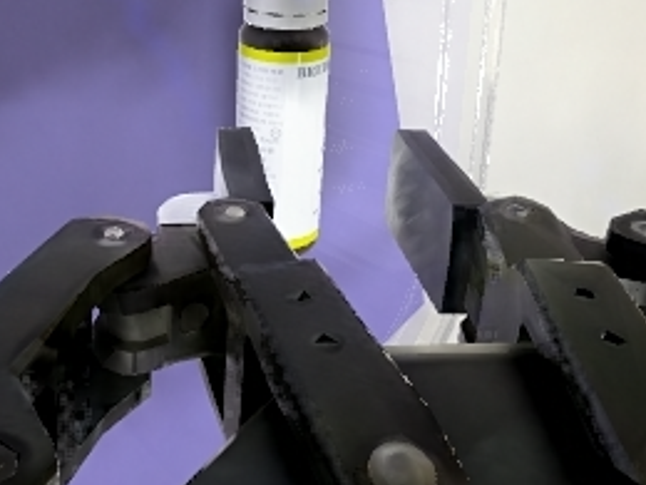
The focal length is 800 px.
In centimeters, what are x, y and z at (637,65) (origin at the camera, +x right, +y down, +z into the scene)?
(15.8, -9.2, 42.7)

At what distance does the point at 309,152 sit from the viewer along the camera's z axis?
20.9cm

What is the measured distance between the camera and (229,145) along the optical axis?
153 millimetres

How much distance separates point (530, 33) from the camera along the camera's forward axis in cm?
33.3

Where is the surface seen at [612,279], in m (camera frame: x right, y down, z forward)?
(0.035, 0.004, 0.107)

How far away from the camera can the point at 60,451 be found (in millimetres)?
103

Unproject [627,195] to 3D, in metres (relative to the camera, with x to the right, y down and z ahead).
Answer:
(0.168, -0.030, 0.482)

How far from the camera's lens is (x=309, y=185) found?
0.704ft

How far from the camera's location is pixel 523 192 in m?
0.381

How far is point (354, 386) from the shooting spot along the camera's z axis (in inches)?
3.28

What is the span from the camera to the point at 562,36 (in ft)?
1.165

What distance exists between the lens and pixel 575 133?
40.0cm
